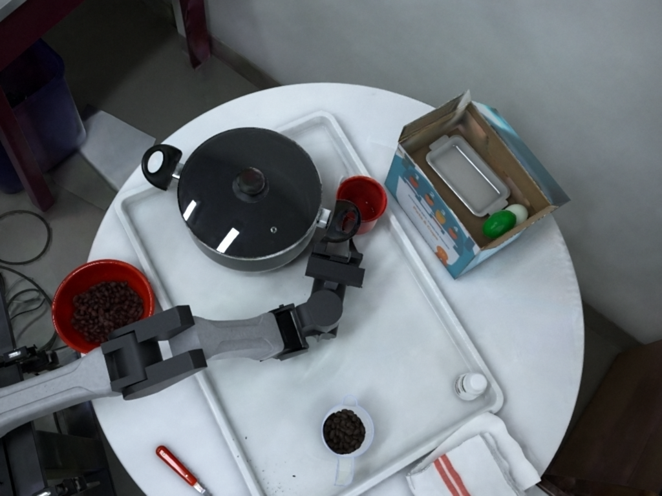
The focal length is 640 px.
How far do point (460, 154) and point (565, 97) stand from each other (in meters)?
0.325

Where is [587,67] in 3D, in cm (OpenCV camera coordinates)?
(49.8, -35.0, 124.5)

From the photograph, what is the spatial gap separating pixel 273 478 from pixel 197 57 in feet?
4.907

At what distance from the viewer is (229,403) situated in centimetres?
107.7

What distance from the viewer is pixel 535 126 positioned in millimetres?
1465

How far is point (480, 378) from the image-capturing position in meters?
1.064

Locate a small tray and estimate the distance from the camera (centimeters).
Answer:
(452, 158), 118.4 centimeters

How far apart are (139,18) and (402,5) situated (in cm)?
115.0

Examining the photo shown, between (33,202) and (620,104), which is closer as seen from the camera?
(620,104)

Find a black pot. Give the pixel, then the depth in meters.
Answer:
(228, 264), 1.095 meters

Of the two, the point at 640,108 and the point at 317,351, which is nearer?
the point at 317,351

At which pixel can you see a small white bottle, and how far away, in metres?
(465, 382), 1.078 metres

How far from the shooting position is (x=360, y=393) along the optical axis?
3.625 ft

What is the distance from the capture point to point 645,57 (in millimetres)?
1149

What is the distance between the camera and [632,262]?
162.5 centimetres

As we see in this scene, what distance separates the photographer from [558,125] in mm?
1417

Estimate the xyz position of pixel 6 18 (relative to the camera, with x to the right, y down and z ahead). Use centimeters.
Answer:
(-67.4, -47.7, 133.4)

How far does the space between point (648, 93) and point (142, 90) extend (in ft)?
5.038

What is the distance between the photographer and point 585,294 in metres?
1.880

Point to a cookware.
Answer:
(258, 209)

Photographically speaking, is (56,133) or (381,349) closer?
(381,349)
